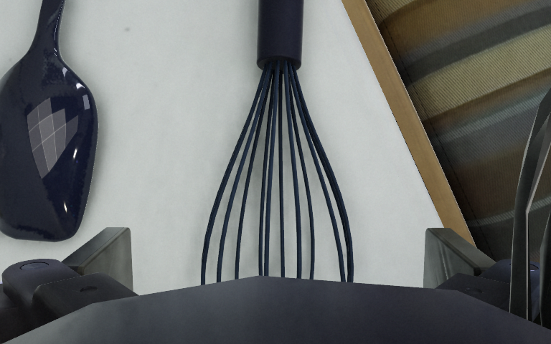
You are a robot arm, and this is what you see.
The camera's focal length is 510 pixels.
> Who is nearer to the camera, the spot at column 385, row 91 or the dark whisk located at column 281, row 18? Answer in a sentence.
The closer one is the dark whisk located at column 281, row 18.
> Find the depth of the spot at column 216, row 30. (in centimetres) No need to be exact. Tell me briefly.
Around 26 centimetres.
> Is distance camera to the spot at column 195, row 192 smaller than 40 centimetres?
Yes.
> Estimate depth: the spot at column 92, row 84. (in centimetres) No need to be exact. Answer in a sentence.
I'd say 25 centimetres.
